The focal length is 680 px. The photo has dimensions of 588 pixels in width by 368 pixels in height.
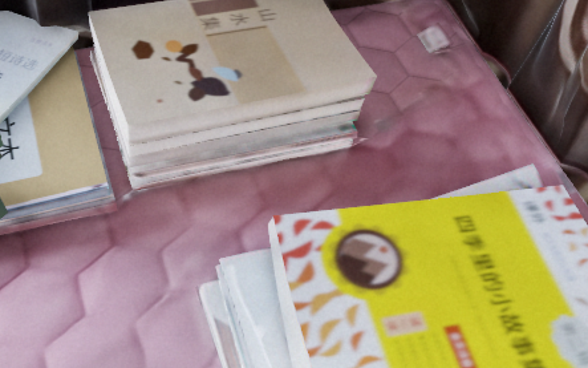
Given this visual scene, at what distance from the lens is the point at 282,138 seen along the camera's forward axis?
621mm

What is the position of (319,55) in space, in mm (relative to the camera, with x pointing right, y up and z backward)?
(22, 114, -606)

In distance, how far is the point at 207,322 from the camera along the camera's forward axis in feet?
1.734

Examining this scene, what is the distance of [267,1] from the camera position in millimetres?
644

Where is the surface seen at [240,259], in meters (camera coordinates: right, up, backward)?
(-0.042, -0.060, -0.545)

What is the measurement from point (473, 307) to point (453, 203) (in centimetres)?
9.8

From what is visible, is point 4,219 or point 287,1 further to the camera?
point 287,1

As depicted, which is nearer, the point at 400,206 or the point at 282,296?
the point at 282,296

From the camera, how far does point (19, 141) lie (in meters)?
0.586

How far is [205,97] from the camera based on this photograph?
22.00 inches

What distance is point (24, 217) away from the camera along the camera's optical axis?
1.842 ft

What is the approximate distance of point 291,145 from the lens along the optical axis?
24.40 inches

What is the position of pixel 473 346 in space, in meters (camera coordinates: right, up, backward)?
(0.131, -0.119, -0.493)

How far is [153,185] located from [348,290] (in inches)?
8.00

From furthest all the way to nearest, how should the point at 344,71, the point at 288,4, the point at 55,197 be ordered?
1. the point at 288,4
2. the point at 344,71
3. the point at 55,197

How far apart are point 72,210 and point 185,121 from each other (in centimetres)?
12.1

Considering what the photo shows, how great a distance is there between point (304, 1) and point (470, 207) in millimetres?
249

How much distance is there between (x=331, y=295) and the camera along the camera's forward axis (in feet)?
1.665

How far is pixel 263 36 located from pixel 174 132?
0.127m

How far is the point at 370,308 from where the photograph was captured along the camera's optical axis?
0.504 meters

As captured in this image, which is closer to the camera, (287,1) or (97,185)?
(97,185)

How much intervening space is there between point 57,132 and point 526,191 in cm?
41.1

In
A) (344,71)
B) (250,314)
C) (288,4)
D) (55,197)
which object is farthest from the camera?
(288,4)
